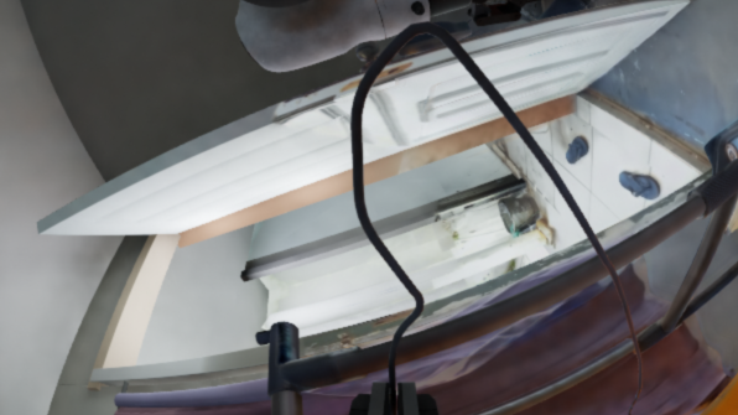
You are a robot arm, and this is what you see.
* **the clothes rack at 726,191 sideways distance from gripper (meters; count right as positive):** 0.29
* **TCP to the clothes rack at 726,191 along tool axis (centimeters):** 10
